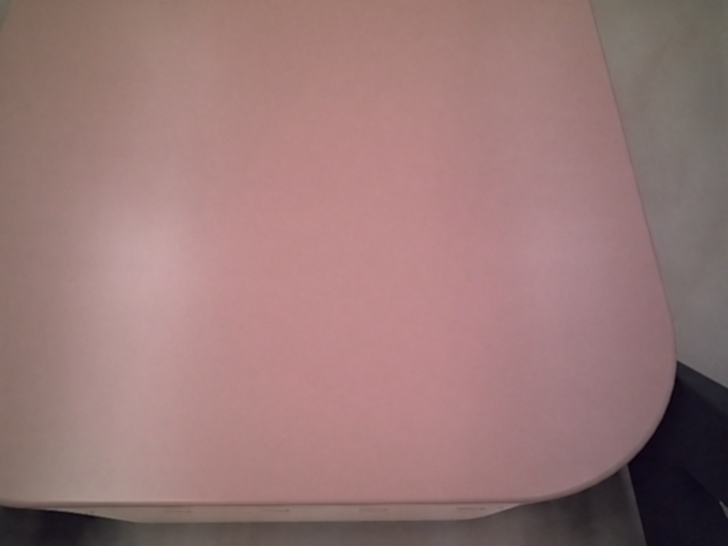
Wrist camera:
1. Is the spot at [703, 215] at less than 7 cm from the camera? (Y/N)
N
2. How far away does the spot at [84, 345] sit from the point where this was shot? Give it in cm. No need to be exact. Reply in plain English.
7 cm from the camera.
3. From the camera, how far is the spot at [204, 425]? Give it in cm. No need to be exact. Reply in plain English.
6 cm or so.
